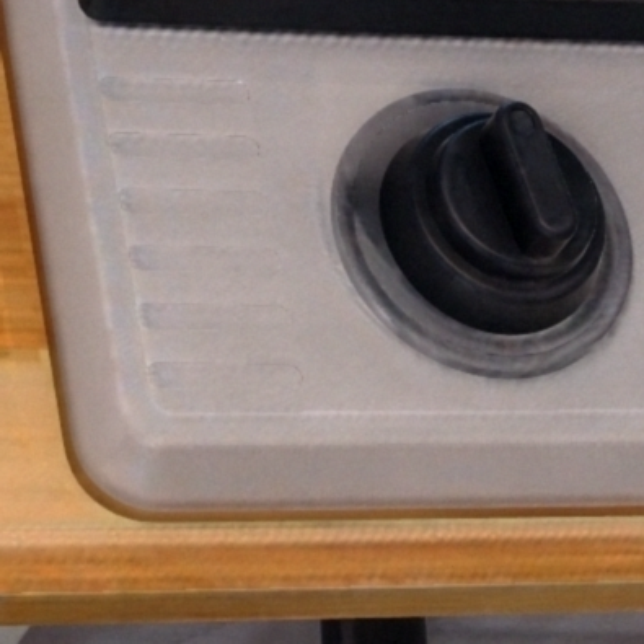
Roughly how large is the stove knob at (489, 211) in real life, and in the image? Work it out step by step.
True span: about 3.5 cm
Endpoints: (443, 120), (548, 328)
Span in pixels = sqrt((548 - 443)^2 + (328 - 120)^2) = 233 px
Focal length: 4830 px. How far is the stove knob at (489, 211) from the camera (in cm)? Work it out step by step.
Depth = focal length * true span / span in pixels = 4830 * 3.5 / 233 = 72.6 cm
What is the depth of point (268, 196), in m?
0.725
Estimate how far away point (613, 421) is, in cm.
73.0
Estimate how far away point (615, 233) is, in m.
0.745
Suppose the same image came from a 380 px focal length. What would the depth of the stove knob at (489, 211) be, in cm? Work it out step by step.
Depth = focal length * true span / span in pixels = 380 * 3.5 / 233 = 5.7 cm
